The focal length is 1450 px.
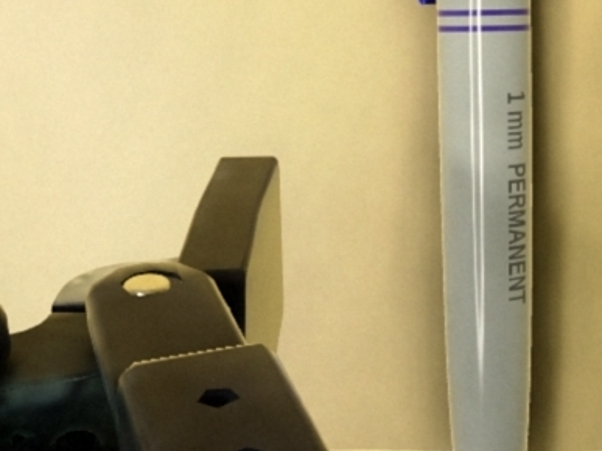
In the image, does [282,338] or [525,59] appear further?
[282,338]

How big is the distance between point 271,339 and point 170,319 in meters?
0.04

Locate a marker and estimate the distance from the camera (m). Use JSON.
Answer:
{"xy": [500, 227], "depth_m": 0.241}

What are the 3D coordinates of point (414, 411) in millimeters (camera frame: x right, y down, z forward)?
(20, 33, 262)

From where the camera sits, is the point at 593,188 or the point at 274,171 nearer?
the point at 274,171

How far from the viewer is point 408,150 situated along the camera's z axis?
0.840 feet

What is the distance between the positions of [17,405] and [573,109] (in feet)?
0.48

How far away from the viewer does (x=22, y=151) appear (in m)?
0.26

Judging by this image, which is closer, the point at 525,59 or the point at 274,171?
the point at 274,171

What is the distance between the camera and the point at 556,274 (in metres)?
0.26

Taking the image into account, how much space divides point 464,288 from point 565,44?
0.05 m

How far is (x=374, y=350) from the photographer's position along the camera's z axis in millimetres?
261

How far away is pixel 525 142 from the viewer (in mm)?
241

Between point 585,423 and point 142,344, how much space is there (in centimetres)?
15.1

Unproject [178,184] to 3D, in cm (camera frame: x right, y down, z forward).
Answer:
(-2.2, -0.7, 26.1)

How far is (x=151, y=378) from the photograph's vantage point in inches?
4.38

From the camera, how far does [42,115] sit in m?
0.26

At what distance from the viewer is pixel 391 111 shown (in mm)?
255
